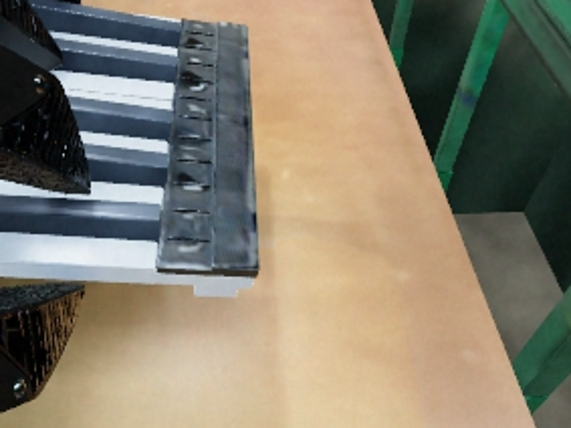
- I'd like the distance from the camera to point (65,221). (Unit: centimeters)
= 19.1
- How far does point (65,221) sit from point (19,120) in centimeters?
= 5.9
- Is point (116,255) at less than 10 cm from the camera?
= no
